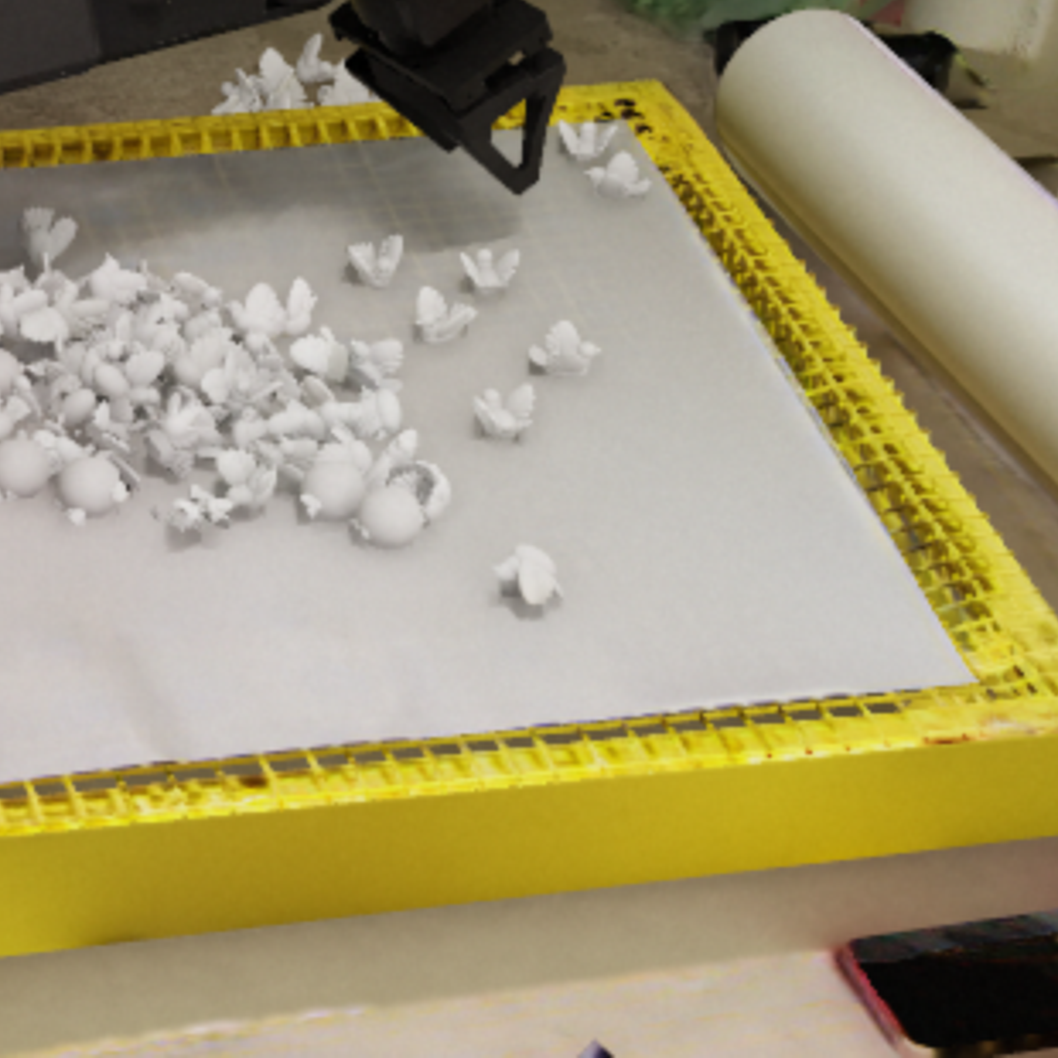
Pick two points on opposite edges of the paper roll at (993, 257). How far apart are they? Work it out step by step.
Physical size ≈ 10.1 cm
Endpoints: (904, 344), (1055, 198)
Size in the image = √((1055 − 904)² + (344 − 198)²) = 210 px
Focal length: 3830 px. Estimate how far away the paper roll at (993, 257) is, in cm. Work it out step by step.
Depth = focal length × physical size ÷ size in the image = 3830 × 10.1 ÷ 210 = 184.2 cm
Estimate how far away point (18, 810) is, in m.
1.503
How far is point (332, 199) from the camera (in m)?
1.974
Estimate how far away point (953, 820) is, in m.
1.570
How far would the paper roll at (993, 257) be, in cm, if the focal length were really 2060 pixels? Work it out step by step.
Depth = focal length × physical size ÷ size in the image = 2060 × 10.1 ÷ 210 = 99.1 cm
